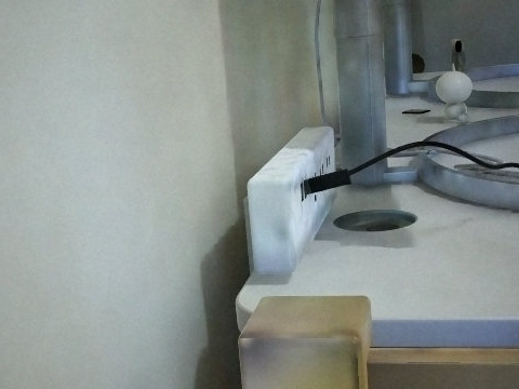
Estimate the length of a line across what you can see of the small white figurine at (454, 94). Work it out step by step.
Physical size ≈ 7.6 cm
Endpoints: (454, 64), (454, 122)
Apparent size = 122 − 64 = 58 px
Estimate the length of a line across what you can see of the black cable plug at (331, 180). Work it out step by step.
Physical size ≈ 3.2 cm
Endpoints: (305, 187), (349, 176)
Apparent size = √((349 − 305)² + (187 − 176)²) = 45 px
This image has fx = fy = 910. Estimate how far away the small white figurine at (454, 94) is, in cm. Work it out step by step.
Depth = focal length × physical size / apparent size = 910 × 7.6 / 58 = 119.2 cm
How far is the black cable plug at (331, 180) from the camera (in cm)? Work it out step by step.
Depth = focal length × physical size / apparent size = 910 × 3.2 / 45 = 64.7 cm
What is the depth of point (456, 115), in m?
1.166
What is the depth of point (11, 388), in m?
0.365
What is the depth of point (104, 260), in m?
0.464
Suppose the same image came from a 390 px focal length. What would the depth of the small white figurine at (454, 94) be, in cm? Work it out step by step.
Depth = focal length × physical size / apparent size = 390 × 7.6 / 58 = 51.1 cm
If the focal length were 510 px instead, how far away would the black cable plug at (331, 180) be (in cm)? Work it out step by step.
Depth = focal length × physical size / apparent size = 510 × 3.2 / 45 = 36.3 cm
